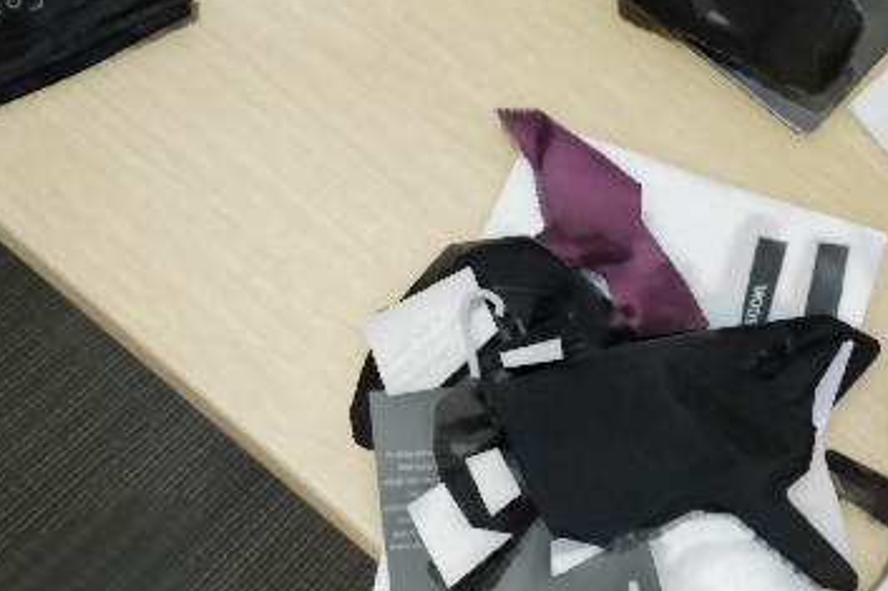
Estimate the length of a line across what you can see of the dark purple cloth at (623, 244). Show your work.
Actual span ≈ 14.6 cm
Edge pixels: (516, 145), (711, 326)
Apparent span = sqrt((711 - 516)^2 + (326 - 145)^2) = 266 px
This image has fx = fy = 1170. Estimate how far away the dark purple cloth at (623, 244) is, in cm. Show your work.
Depth = focal length * actual span / apparent span = 1170 * 14.6 / 266 = 64.2 cm
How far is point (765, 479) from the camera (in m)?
0.568
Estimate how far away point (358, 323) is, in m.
0.579
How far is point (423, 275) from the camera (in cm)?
57.8
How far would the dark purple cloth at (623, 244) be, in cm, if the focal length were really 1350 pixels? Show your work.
Depth = focal length * actual span / apparent span = 1350 * 14.6 / 266 = 74.1 cm
